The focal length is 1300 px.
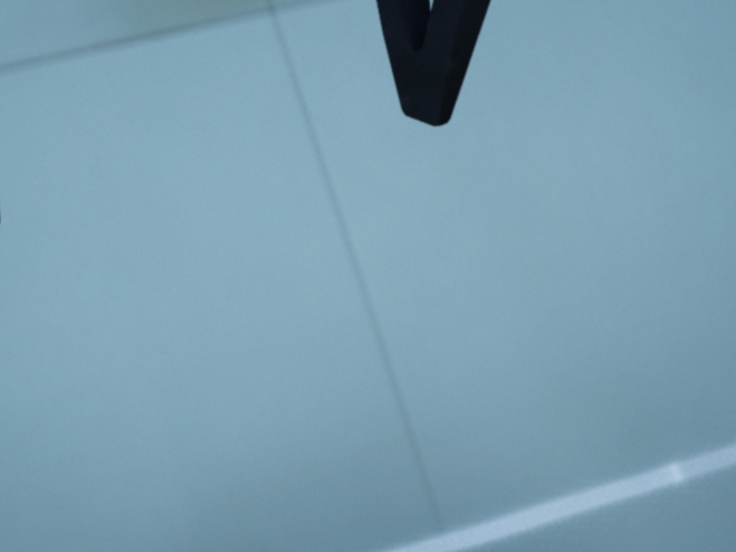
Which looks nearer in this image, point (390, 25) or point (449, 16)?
point (449, 16)

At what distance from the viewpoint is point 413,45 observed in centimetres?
26.5

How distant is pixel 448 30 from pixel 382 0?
2.6 centimetres

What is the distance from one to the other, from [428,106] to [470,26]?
0.84 inches

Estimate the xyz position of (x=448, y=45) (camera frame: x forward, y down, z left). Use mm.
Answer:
(252, -45, -16)

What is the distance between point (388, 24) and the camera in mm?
271

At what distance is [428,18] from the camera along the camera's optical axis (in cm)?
26.8

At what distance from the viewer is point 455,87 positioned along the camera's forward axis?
0.259 meters

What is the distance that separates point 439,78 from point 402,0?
20mm

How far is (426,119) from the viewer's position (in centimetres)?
26.7

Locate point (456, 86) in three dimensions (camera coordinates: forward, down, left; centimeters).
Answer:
(25.9, -3.8, -1.8)

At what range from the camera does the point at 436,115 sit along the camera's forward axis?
0.263 metres

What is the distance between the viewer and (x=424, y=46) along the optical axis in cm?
26.0

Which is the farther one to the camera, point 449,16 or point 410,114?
point 410,114

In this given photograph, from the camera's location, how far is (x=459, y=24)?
0.815 feet

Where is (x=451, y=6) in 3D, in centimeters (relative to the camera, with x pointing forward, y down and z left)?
(24.9, -5.2, -1.6)

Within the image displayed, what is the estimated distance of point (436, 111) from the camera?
262mm
